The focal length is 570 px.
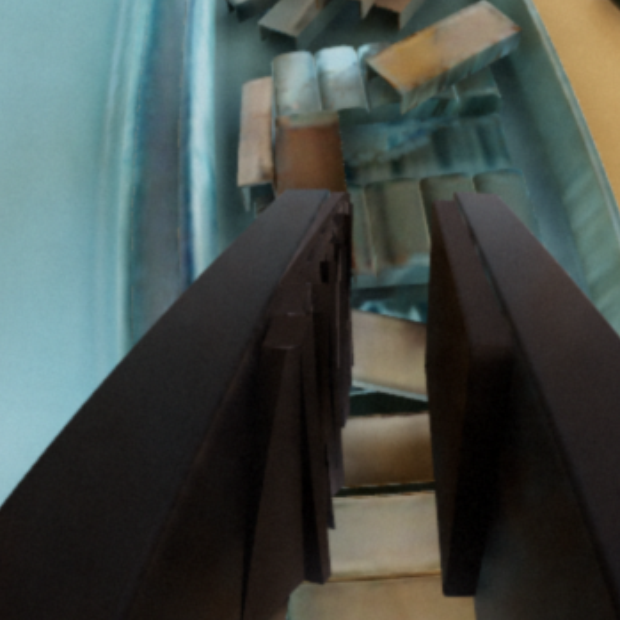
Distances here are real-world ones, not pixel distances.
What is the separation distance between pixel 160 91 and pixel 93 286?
4.1 centimetres

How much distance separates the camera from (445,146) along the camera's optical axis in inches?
4.39

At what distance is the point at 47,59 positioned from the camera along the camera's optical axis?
115mm

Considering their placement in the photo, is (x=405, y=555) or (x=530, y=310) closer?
(x=530, y=310)

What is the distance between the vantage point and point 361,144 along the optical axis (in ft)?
0.374

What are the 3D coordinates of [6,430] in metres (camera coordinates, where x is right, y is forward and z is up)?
(-0.053, 0.088, -0.020)

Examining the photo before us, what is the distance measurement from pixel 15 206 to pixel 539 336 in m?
0.101

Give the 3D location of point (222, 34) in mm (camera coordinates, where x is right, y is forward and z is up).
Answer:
(-23, 132, 69)

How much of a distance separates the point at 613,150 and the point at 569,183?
0.026 meters

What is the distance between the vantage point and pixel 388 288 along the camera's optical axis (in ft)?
0.339

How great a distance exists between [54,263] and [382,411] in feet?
0.217

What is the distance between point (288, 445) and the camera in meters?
0.041

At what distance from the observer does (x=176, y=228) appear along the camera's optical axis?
98 millimetres

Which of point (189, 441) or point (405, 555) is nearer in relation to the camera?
point (189, 441)

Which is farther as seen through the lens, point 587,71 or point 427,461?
point 587,71

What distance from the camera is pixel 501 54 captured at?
0.360 feet

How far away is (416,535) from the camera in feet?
0.243

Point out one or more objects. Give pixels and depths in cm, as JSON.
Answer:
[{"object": "tan staple strip", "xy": [437, 52], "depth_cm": 10.5}]
